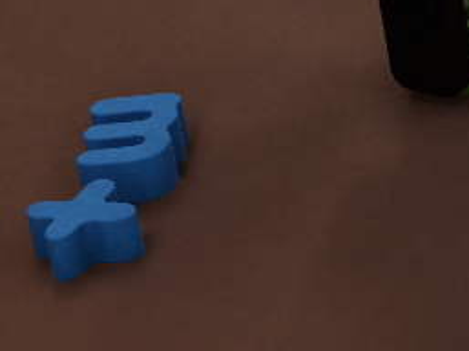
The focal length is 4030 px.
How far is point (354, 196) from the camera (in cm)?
97.8
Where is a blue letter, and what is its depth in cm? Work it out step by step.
Position in the image: (125, 147)
Opposite edges: (86, 148), (184, 148)
Apparent size = 184 - 86 = 98 px
Real size ≈ 2.4 cm
Depth = focal length * real size / apparent size = 4030 * 2.4 / 98 = 98.7 cm
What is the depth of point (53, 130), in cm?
103.2
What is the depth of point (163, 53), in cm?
106.4
